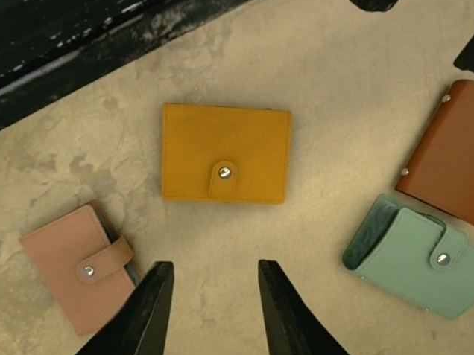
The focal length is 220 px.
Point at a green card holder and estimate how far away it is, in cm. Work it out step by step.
Location: (377, 248)
Opposite edges: (404, 298), (444, 221)
Apparent size = sqrt((444 - 404)^2 + (298 - 221)^2) = 87 px
Real size: about 7.8 cm
Distance = focal length * real size / apparent size = 220 * 7.8 / 87 = 19.7 cm
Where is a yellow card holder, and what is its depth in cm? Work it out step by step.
Location: (226, 170)
Opposite edges: (161, 150), (289, 158)
Apparent size = sqrt((289 - 161)^2 + (158 - 150)^2) = 128 px
Real size: about 10.5 cm
Distance = focal length * real size / apparent size = 220 * 10.5 / 128 = 18.0 cm
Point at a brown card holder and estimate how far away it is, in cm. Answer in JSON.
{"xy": [458, 183], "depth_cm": 19.0}
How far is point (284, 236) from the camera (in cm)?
21.6
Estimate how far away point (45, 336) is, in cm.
22.9
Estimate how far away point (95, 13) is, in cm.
18.9
